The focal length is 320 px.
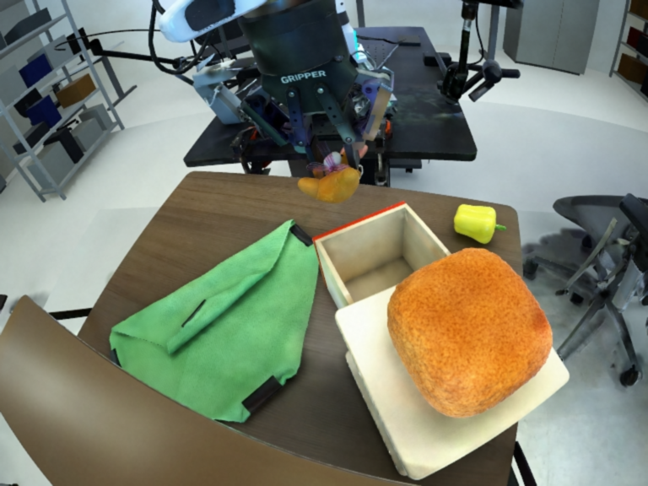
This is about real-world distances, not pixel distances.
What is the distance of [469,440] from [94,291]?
178.4cm

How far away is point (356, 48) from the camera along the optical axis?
670mm

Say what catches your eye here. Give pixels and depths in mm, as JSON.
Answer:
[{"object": "yellow pepper", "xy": [480, 225], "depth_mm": 379}, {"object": "puffy orange square", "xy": [478, 336], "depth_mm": 159}, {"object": "orange plush toy", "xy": [321, 190], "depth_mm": 300}]

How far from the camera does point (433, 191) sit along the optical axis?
147.1 cm

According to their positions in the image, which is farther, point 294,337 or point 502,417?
point 294,337

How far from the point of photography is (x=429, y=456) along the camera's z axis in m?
0.172

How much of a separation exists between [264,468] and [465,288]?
0.569ft

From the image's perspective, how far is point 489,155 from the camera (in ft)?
5.254

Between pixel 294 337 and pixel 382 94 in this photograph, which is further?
pixel 294 337

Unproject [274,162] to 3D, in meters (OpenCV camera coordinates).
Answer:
(-0.287, -0.468, 1.784)

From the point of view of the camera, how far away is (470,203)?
454 millimetres

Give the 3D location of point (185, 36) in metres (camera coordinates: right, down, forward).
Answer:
(-0.081, -0.120, 0.144)

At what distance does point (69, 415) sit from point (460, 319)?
0.335 metres

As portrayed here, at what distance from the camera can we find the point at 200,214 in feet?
1.725

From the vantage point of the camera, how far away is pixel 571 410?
753mm

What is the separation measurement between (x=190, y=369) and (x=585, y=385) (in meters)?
1.255

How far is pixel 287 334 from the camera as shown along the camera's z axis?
14.27 inches
